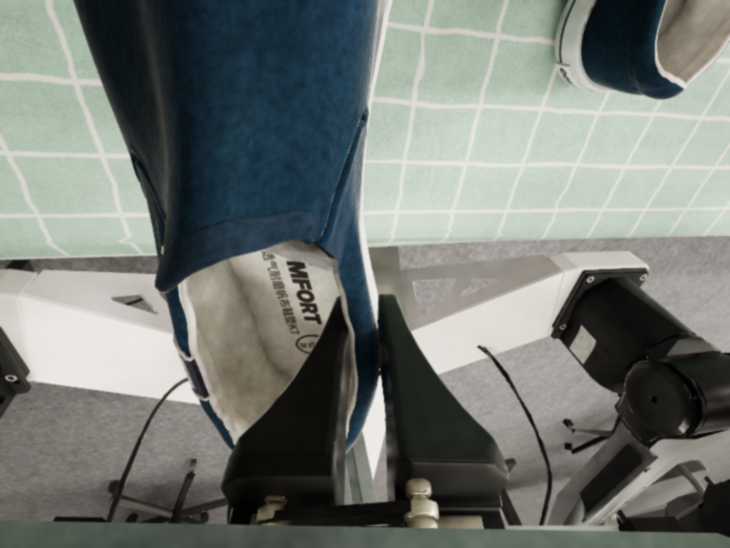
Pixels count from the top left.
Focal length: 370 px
Please tell me the depth of pixel (x=601, y=127) as seen from the camera. Spell it out.
Answer: two hundred seventy-four millimetres
Could you check which is nearer to the camera, pixel (x=538, y=281) or pixel (x=202, y=437)?
Answer: pixel (x=538, y=281)
Which is the more distant of pixel (x=554, y=313) and pixel (x=625, y=402)?
Answer: pixel (x=554, y=313)
How far apart, point to point, are pixel (x=202, y=437) and pixel (x=538, y=281)? Spell it out.
Answer: one thousand seven hundred fifty-four millimetres
If you measured straight from pixel (x=601, y=127) to pixel (x=630, y=88) with a ruler, what would you get? Spell it out.
Answer: eighty-two millimetres
Tell me the distance between the camera and pixel (x=652, y=523). Spell it out.
Answer: eighty-two millimetres
